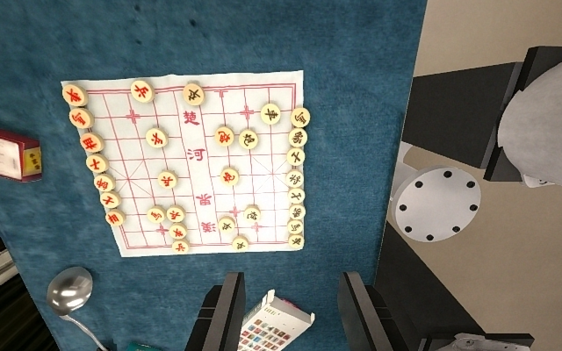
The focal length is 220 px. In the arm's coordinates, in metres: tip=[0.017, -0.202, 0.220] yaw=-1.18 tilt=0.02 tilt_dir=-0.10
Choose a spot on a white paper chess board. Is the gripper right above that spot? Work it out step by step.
White paper chess board: pixel (119, 126)
Where the gripper would land: (283, 159)
Gap right in the image ≈ -0.217 m
Gap up in the image ≈ 0.046 m
Image right, in the arm's axes = (cos(yaw), sin(yaw)) = (cos(-1.18), sin(-1.18)) = (0.381, -0.925)
Image up, in the arm's axes = (-sin(yaw), cos(yaw)) = (0.925, 0.381)
Move = gap right × image right + gap up × image up = -0.217 × (0.381, -0.925) + 0.046 × (0.925, 0.381) = (-0.040, 0.218) m
New position = tip + move = (0.017, -0.202) + (-0.040, 0.218) = (-0.023, 0.016) m
Length of the move = √((-0.040)² + 0.218²) = 0.222 m
Lined up (within 0.02 m)? 0.222 ≥ 0.02, so no
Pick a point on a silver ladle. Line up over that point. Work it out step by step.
Silver ladle: pixel (67, 294)
Where the gripper would land: (283, 159)
Gap right in the image ≈ -0.337 m
Gap up in the image ≈ -0.207 m
Image right, in the arm's axes = (cos(yaw), sin(yaw)) = (cos(-1.18), sin(-1.18)) = (0.381, -0.925)
Image up, in the arm's axes = (-sin(yaw), cos(yaw)) = (0.925, 0.381)
Move = gap right × image right + gap up × image up = -0.337 × (0.381, -0.925) + (-0.207) × (0.925, 0.381) = (-0.320, 0.233) m
New position = tip + move = (0.017, -0.202) + (-0.320, 0.233) = (-0.303, 0.031) m
Length of the move = √((-0.320)² + 0.233²) = 0.396 m
Lined up before the move (within 0.02 m)? 0.396 ≥ 0.02, so no
